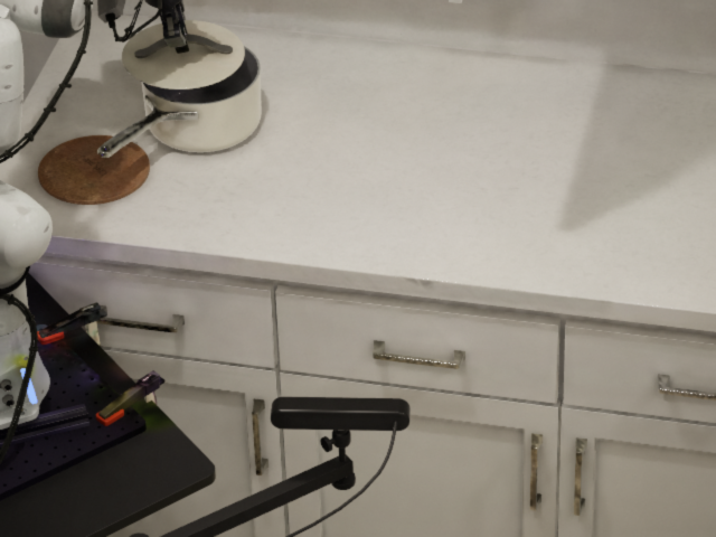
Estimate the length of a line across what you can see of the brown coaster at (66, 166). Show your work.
Physical size: about 18.4 cm
Edges: (38, 170), (149, 170)
Size in pixels = 149 - 38 = 111 px
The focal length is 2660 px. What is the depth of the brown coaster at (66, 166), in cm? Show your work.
Depth = focal length * physical size / size in pixels = 2660 * 18.4 / 111 = 440.9 cm
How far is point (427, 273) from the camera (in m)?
4.149
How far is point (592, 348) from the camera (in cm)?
416.7
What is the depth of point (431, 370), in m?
4.268
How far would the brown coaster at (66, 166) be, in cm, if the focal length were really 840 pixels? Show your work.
Depth = focal length * physical size / size in pixels = 840 * 18.4 / 111 = 139.2 cm
